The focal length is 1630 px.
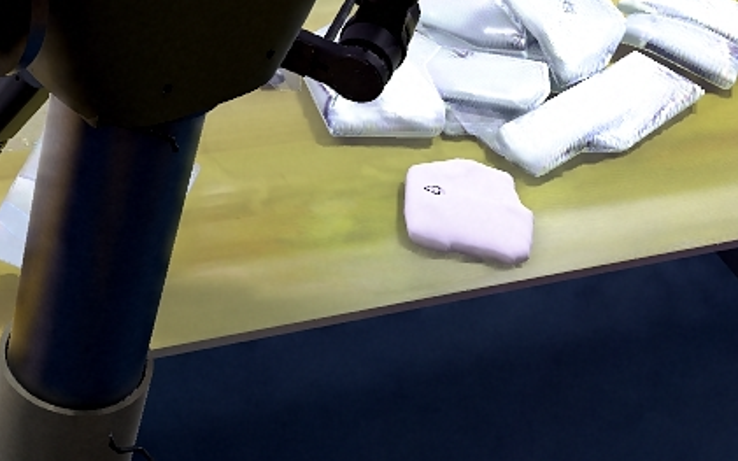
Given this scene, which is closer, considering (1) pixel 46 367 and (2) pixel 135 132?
(2) pixel 135 132

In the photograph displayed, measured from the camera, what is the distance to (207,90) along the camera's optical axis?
132.0 centimetres

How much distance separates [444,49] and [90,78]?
1.312 m

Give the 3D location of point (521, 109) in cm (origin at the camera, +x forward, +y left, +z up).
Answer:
(244.5, -22.6, 18.0)

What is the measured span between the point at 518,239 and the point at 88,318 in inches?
35.11

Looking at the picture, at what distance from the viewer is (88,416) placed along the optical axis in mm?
1577

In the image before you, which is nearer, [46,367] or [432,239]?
[46,367]

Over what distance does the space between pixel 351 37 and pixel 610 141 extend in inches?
32.15

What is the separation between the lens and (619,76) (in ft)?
8.435

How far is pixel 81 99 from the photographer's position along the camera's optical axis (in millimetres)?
1268

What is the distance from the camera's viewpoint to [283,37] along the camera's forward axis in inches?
53.17

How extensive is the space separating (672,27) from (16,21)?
1.725 meters

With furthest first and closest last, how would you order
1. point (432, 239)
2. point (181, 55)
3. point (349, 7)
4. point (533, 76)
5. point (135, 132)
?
point (533, 76)
point (432, 239)
point (349, 7)
point (135, 132)
point (181, 55)

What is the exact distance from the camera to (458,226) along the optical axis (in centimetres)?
224.0

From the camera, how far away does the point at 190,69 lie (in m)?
1.283

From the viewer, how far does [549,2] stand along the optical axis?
259.5 cm

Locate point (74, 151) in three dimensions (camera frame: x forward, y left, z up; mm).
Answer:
(1385, 251, 67)

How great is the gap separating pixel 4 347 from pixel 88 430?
0.120 meters

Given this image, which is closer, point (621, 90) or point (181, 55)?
point (181, 55)

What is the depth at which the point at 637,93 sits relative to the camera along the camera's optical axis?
2564 mm

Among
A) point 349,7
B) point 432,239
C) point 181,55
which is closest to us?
point 181,55

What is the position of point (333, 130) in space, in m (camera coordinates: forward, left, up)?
(2.335, 0.050, 0.143)

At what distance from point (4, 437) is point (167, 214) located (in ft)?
1.114
